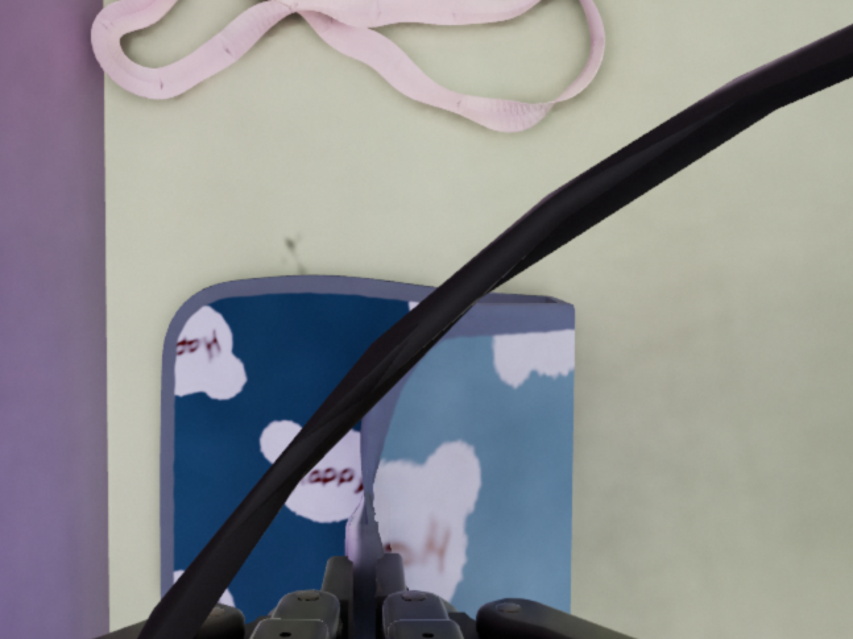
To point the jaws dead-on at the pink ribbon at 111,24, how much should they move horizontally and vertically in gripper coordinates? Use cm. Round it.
Go 13 centimeters to the left and 23 centimeters up.
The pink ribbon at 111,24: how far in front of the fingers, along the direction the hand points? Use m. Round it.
Approx. 0.21 meters.
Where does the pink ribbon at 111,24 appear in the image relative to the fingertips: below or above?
The pink ribbon at 111,24 appears above the fingertips in the image.
